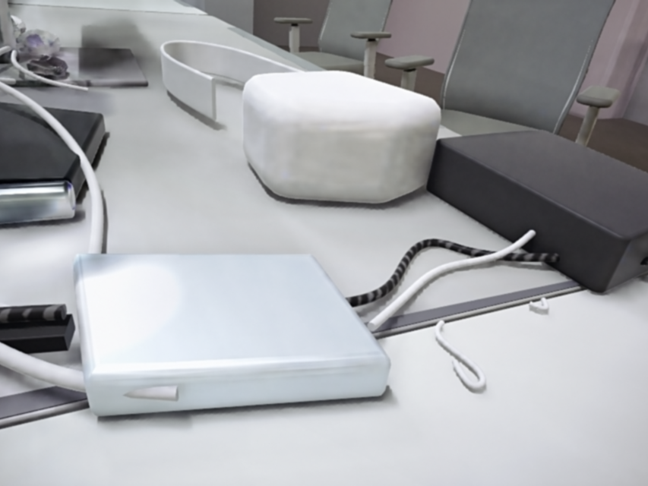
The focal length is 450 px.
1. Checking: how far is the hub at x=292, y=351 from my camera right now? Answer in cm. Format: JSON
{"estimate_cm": 16.1}
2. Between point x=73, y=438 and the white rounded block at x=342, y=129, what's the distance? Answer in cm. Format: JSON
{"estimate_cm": 21.8}
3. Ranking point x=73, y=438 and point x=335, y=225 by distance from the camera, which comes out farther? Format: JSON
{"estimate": "point x=335, y=225"}
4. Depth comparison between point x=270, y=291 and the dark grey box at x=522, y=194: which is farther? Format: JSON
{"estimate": "dark grey box at x=522, y=194"}
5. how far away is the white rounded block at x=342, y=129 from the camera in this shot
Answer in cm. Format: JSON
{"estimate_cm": 28.8}
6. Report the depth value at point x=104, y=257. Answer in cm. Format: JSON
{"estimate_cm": 19.9}
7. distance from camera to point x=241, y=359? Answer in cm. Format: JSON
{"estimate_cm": 15.5}
